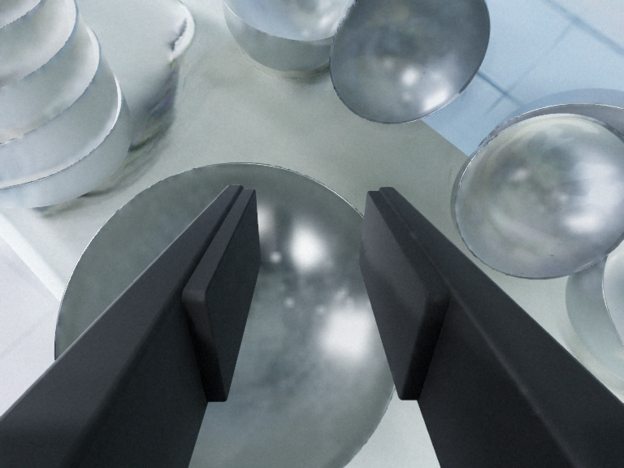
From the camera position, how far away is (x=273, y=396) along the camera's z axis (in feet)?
0.39

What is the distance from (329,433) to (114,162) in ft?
0.63

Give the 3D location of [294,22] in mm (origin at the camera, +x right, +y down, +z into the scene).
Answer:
(-18, -217, 293)

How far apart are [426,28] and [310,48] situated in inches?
3.83

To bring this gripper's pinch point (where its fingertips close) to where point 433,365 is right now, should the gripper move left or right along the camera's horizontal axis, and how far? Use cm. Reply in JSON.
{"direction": "right", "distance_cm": 1.8}

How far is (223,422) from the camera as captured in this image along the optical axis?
0.349 ft

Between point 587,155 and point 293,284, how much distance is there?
0.766 ft

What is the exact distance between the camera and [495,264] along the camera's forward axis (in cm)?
22.3

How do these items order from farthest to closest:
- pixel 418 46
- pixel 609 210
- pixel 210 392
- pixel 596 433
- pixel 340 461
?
pixel 418 46 → pixel 609 210 → pixel 340 461 → pixel 210 392 → pixel 596 433

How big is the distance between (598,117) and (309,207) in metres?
0.22

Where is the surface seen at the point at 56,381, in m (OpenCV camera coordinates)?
(-0.021, 0.012, 0.024)

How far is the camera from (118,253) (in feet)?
0.34

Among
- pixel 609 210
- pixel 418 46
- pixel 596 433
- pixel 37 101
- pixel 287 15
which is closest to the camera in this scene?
pixel 596 433

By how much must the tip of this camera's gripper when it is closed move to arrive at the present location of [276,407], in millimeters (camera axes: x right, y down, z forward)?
(-14, 71, 38)

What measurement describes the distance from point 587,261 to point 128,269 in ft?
0.94

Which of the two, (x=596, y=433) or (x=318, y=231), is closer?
(x=596, y=433)

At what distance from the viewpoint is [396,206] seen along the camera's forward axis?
0.198 ft

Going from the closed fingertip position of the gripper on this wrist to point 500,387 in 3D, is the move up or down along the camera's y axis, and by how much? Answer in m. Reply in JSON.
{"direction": "down", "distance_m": 0.016}

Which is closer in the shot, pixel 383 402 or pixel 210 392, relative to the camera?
pixel 210 392

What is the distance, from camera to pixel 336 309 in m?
0.14

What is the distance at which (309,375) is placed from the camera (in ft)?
0.41

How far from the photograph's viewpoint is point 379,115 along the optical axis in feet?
0.90

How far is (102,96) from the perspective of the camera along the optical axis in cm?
15.3

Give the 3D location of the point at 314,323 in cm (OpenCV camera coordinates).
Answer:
(0.1, 4.3, 13.8)

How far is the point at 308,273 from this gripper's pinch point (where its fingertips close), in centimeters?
7.2

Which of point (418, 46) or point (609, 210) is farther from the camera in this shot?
point (418, 46)
